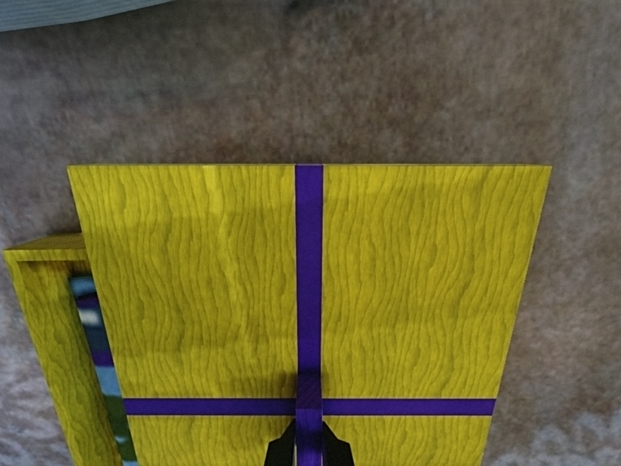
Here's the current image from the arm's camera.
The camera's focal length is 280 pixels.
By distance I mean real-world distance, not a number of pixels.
point-to-point distance the spot at pixel (x=472, y=0)–the spot at pixel (x=60, y=209): 13.5 inches.
distance from the spot at pixel (x=542, y=62) to the spot at pixel (x=351, y=162): 6.0 inches.
the spot at pixel (x=472, y=0) z-depth: 7.4 inches.
depth to the spot at pixel (x=342, y=128): 8.2 inches.
point-to-point distance the spot at pixel (x=342, y=128)–the spot at pixel (x=386, y=369): 6.6 inches.
the spot at pixel (x=542, y=62) z distance from camera: 7.8 inches.
farthest of the spot at pixel (x=60, y=209) and the spot at pixel (x=386, y=369): The spot at pixel (x=60, y=209).
